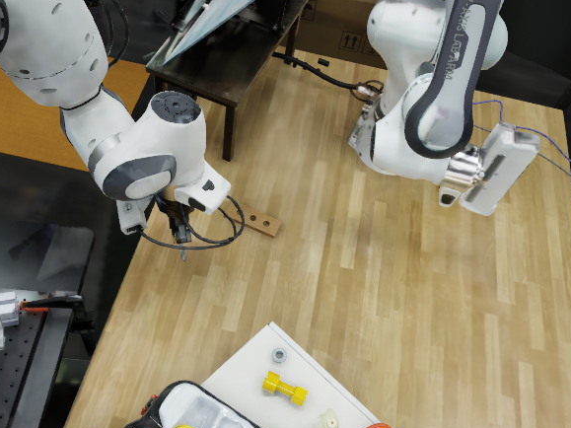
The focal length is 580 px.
closest to cam between the large rectangular panel at 211,17 and the bottle at 328,426?
The bottle.
the depth at the wooden block at 257,226?
About 1189 millimeters.
Report the depth difference of the point at 525,377 with respect to the point at 45,33.
About 530 millimeters.
Say how far the bottle at 328,426 is from the large rectangular panel at 211,17.
About 769 millimeters.
the depth at the point at 467,292?
About 1175 millimeters.
checking depth order, the point at 309,123 or the point at 126,404 nearer the camera?
The point at 126,404.
Could you tell me how far apart the point at 180,331 and the wooden block at 257,226 really are?
About 269 millimeters.
